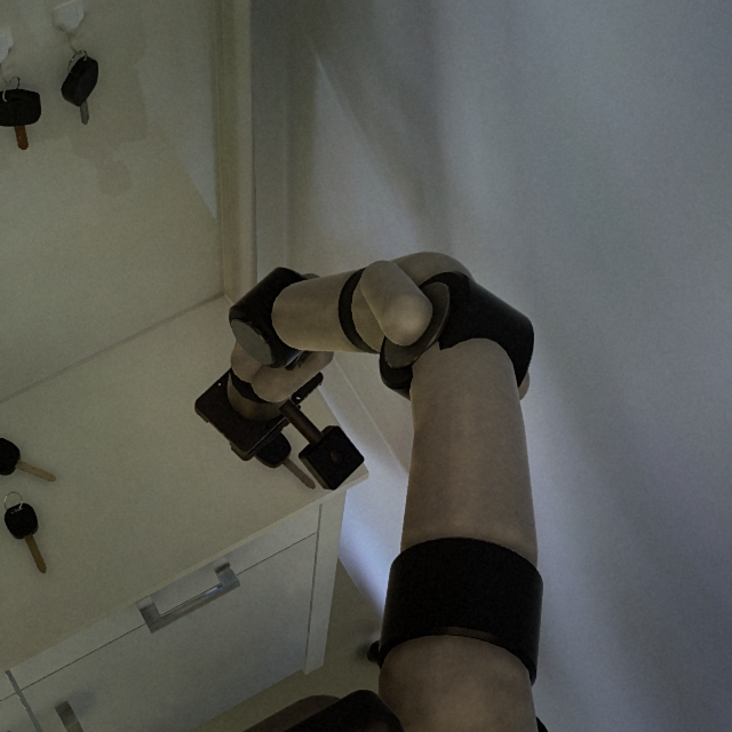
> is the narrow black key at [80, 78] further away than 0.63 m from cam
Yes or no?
Yes.
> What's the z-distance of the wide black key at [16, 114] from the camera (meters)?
1.25 m.
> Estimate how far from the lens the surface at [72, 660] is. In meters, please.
1.73 m.
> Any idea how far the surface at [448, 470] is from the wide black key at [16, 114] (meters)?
0.46 m.
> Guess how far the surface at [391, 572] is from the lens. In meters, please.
0.98 m.
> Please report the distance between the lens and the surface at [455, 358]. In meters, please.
1.07 m.
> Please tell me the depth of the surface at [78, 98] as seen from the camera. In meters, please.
1.26 m.
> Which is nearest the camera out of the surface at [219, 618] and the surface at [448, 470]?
The surface at [448, 470].
